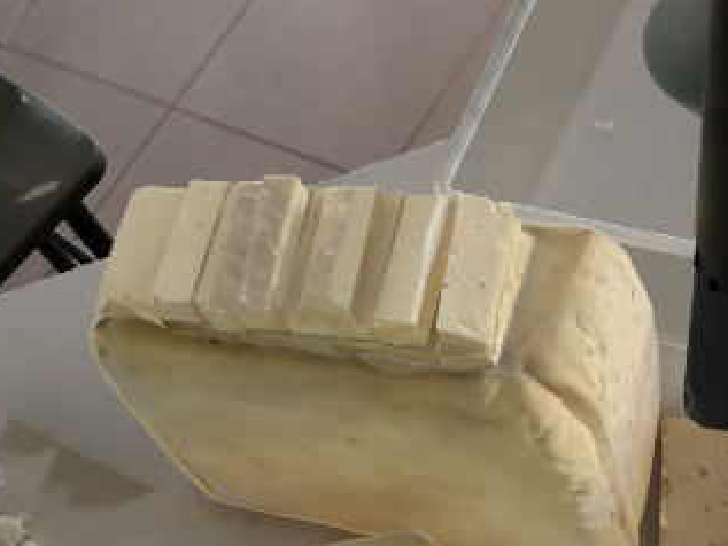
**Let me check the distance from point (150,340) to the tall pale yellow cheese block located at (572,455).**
Roughly 0.146 m in a straight line.

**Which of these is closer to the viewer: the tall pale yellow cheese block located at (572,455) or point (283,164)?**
The tall pale yellow cheese block located at (572,455) is closer to the camera.

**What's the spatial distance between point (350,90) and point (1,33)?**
Best guess: 0.550 m.

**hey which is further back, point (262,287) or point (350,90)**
Point (350,90), I'd say.

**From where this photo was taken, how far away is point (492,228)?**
0.440 m from the camera.

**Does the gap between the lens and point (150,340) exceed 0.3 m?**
yes

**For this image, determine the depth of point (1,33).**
Its depth is about 1.933 m.

